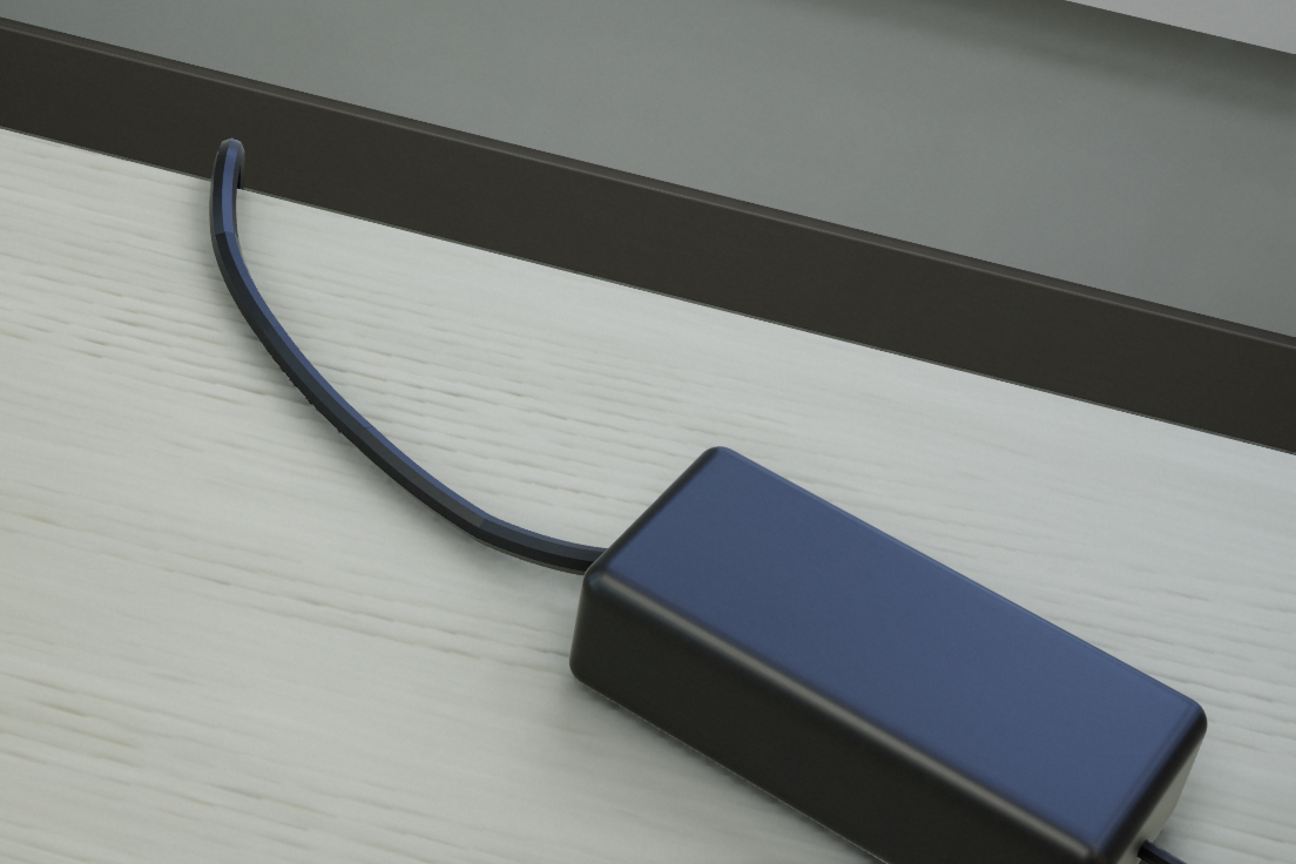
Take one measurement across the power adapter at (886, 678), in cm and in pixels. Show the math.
True size ~ 5.5 cm
Opposite edges: (811, 818), (947, 565)
Apparent size = sqrt((947 - 811)**2 + (818 - 565)**2) = 287 px
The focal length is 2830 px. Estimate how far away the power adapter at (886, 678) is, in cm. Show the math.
Depth = focal length * true size / apparent size = 2830 * 5.5 / 287 = 54.2 cm
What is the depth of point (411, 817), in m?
0.515
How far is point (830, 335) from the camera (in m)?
1.770
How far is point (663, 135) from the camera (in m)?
1.717
